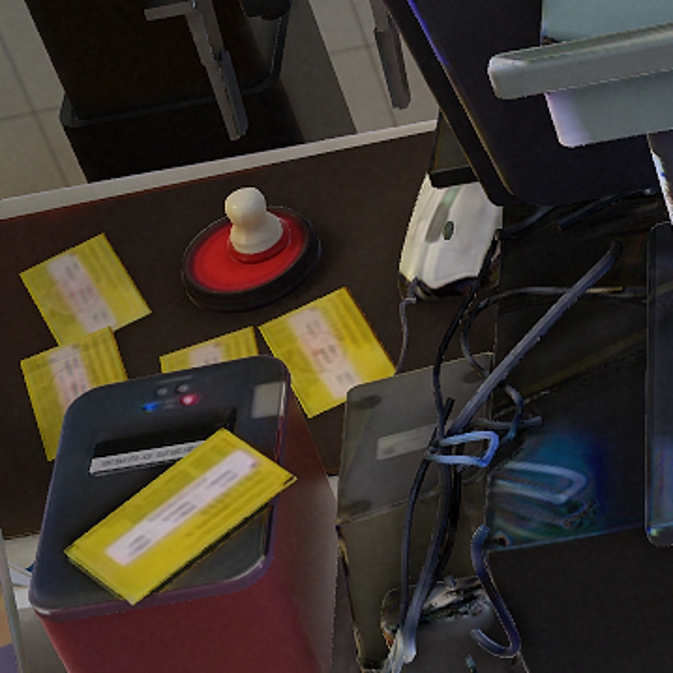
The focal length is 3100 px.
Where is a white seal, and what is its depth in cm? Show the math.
Position in the image: (252, 227)
Edges: (257, 189), (260, 262)
Size in pixels = √((260 - 257)² + (262 - 189)²) = 73 px
Physical size ≈ 4.1 cm
Depth = focal length · physical size / size in pixels = 3100 · 4.1 / 73 = 174.1 cm
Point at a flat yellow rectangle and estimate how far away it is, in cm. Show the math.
Position in the image: (169, 518)
Edges: (97, 578), (260, 452)
Size in pixels = √((260 - 97)² + (578 - 452)²) = 206 px
Physical size ≈ 9.8 cm
Depth = focal length · physical size / size in pixels = 3100 · 9.8 / 206 = 147.5 cm
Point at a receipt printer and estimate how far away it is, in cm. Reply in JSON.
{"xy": [227, 621], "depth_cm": 143.1}
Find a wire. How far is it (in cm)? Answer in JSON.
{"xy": [557, 310], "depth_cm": 144.8}
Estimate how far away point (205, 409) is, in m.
1.510
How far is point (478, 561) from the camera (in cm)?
138.6
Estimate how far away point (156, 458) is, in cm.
148.9
